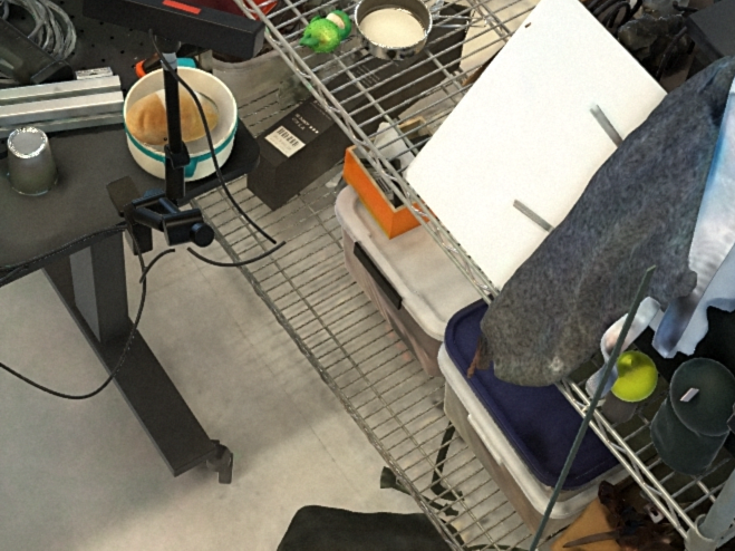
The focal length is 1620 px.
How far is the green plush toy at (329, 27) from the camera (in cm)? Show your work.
Physical size ≈ 6.3 cm
Opposite edges: (310, 49), (344, 12)
Size in the image = √((344 - 310)² + (49 - 12)²) = 50 px
Distance = focal length · physical size / size in the image = 1620 · 6.3 / 50 = 204.1 cm
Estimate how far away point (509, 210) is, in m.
1.83
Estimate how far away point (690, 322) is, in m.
1.61
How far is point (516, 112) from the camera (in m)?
1.83
